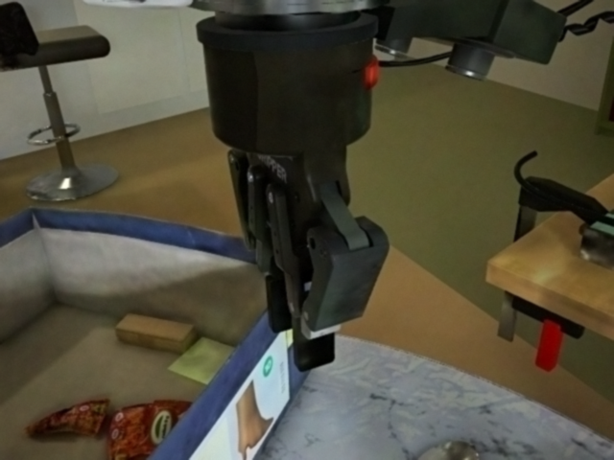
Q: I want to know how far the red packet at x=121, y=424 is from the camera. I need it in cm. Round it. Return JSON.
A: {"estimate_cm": 48}
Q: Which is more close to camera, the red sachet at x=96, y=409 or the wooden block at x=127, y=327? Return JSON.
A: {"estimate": "red sachet"}
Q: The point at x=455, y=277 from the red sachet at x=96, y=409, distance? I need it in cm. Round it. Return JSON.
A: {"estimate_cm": 157}
